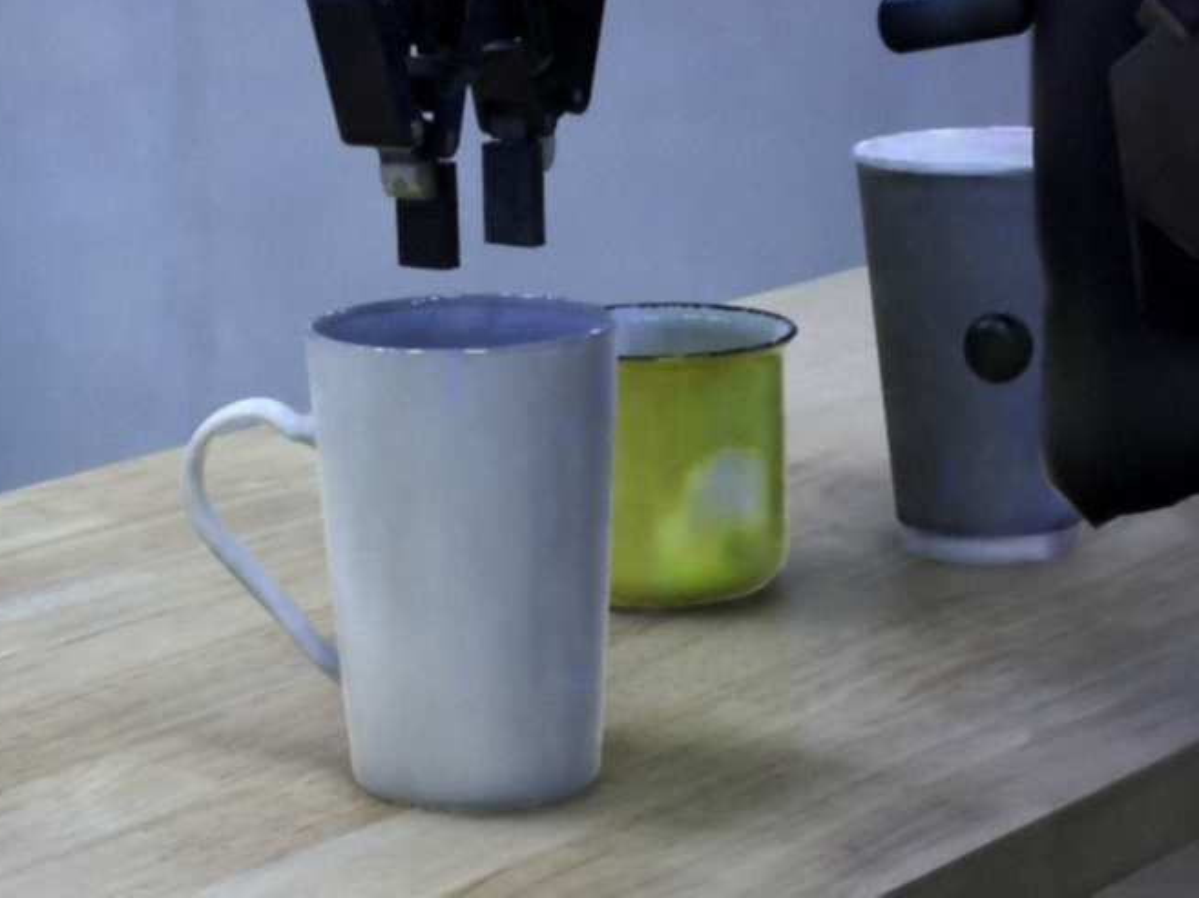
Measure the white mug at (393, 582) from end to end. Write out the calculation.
Real size ~ 14.1 cm
Edges: (387, 799), (403, 297)
Apparent size = sqrt((403 - 387)**2 + (799 - 297)**2) = 502 px
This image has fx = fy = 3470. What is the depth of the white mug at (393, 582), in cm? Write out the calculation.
Distance from the camera = focal length * real size / apparent size = 3470 * 14.1 / 502 = 97.5 cm
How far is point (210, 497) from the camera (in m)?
1.30
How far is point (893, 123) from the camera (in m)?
2.92
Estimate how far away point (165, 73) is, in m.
2.32
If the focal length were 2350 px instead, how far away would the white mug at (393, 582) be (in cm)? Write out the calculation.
Distance from the camera = focal length * real size / apparent size = 2350 * 14.1 / 502 = 66.0 cm
